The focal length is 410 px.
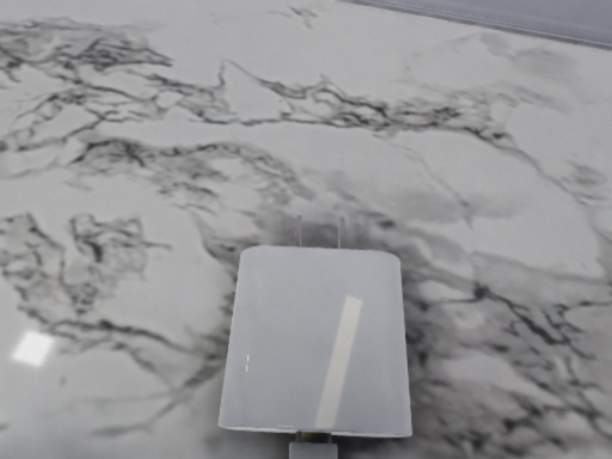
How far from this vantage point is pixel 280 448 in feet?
0.345

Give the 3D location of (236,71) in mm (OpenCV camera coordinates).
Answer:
(-30, -68, 173)

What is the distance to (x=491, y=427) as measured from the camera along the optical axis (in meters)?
0.108

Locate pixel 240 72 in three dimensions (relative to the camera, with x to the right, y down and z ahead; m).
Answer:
(-0.028, -0.067, 0.173)

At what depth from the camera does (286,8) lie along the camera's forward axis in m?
0.194

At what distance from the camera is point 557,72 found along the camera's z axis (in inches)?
6.91

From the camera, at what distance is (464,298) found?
0.412 ft

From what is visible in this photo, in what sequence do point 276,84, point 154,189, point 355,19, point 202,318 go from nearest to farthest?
point 202,318, point 154,189, point 276,84, point 355,19

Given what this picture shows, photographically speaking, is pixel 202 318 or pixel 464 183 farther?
pixel 464 183

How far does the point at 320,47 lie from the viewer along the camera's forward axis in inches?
7.13

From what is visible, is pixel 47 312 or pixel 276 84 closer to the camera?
pixel 47 312

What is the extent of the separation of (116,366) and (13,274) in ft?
0.155

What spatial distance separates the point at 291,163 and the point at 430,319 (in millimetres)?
73

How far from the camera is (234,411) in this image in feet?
0.280

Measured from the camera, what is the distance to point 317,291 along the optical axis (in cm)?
9.7

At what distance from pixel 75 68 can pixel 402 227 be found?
15.1 centimetres

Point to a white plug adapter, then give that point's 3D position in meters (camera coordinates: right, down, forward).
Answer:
(282, 377), at (-0.005, 0.032, 0.088)

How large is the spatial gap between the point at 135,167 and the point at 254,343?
90mm
